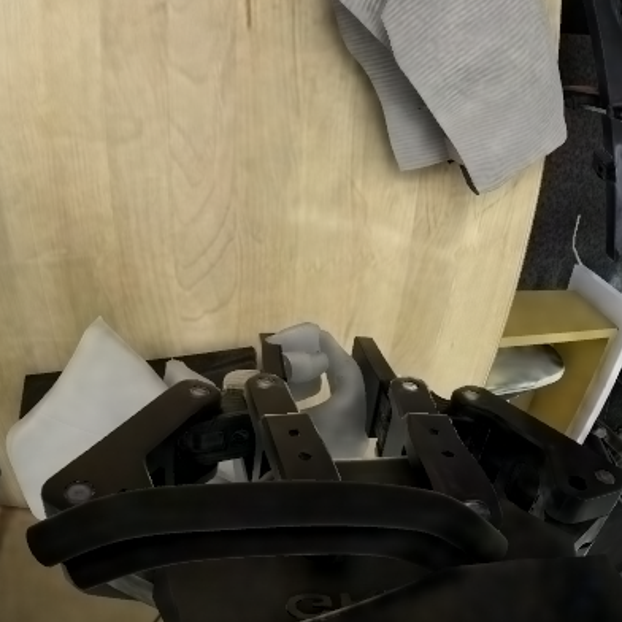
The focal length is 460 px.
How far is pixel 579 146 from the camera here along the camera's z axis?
1.230 m

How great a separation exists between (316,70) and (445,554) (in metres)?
0.276

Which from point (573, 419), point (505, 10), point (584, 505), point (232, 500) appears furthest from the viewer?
point (573, 419)

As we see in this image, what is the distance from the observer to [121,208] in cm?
28.2

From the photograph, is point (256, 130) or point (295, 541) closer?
point (295, 541)

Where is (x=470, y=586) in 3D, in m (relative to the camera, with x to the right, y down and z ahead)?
(0.018, 0.029, 0.041)

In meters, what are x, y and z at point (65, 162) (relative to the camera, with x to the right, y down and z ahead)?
(-0.159, -0.097, 0.259)

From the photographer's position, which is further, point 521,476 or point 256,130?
point 256,130

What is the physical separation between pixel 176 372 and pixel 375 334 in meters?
0.205

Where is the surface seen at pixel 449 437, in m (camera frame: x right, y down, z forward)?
(0.033, 0.029, 0.101)

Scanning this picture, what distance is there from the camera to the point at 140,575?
0.069 meters

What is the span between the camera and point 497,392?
0.551 m

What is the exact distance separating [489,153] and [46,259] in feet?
1.017

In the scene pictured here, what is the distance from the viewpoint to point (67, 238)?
0.936 feet

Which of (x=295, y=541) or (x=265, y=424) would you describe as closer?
(x=295, y=541)

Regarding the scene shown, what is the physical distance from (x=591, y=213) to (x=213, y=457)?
1.633 meters

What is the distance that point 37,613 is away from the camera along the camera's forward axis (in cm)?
31.7

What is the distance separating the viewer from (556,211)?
133.5 centimetres

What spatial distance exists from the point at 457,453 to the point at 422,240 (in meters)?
0.255

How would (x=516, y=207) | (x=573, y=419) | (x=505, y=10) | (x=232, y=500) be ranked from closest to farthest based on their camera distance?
(x=232, y=500)
(x=505, y=10)
(x=516, y=207)
(x=573, y=419)

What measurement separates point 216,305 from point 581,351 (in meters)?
0.521

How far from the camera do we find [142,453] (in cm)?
8.9

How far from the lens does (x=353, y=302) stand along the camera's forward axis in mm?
348
